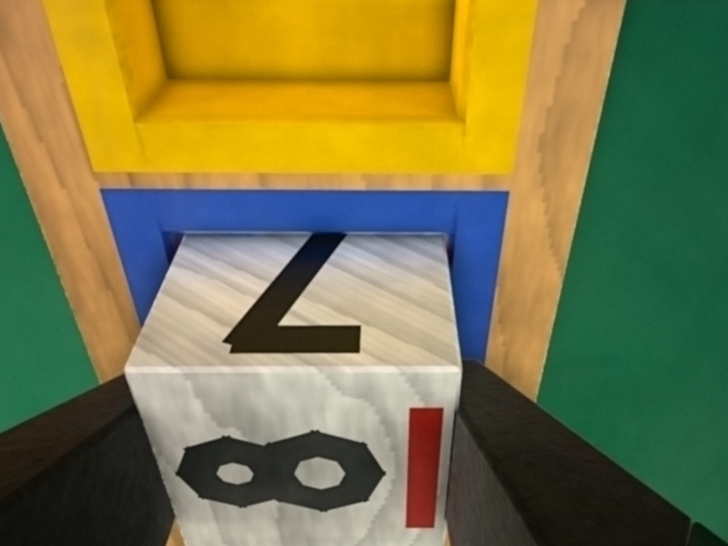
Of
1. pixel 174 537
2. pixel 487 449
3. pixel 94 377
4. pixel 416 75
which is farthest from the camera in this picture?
pixel 94 377

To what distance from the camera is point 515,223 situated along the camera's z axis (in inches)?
2.77

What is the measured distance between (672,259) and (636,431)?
0.056 metres

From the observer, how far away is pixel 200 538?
73mm

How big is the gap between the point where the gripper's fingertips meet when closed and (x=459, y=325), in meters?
0.019

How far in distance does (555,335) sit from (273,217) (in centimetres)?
9.5

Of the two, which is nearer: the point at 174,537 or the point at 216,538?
the point at 216,538

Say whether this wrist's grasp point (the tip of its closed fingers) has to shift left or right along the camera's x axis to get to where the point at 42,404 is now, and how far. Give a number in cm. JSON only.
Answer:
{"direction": "left", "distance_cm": 7.6}

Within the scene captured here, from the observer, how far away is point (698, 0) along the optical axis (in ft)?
0.331

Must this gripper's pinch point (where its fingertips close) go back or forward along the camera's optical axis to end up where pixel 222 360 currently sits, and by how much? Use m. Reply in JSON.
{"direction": "back", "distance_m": 0.020}

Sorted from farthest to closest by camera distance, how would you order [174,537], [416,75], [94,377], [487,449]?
[94,377]
[174,537]
[416,75]
[487,449]

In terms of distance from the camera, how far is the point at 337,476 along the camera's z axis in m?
0.065

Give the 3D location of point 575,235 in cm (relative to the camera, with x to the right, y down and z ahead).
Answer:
(4.3, -0.8, 12.9)

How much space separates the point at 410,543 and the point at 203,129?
5.1 cm

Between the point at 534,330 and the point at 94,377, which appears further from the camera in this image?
the point at 94,377

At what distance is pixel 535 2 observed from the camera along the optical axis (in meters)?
0.056

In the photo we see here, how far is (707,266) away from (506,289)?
0.262ft

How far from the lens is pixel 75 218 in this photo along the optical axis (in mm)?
72

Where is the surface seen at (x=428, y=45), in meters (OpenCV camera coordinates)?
(0.007, -0.025, 0.069)

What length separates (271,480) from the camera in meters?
0.066

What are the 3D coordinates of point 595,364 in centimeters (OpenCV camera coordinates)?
(5.6, 2.2, 15.1)

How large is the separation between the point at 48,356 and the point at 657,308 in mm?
141

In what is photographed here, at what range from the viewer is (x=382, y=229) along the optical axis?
0.234ft

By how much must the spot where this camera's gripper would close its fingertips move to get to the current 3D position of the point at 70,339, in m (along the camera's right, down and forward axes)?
(-0.062, 0.003, 0.073)

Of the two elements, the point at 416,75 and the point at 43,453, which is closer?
the point at 43,453

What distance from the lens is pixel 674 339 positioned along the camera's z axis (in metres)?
0.146
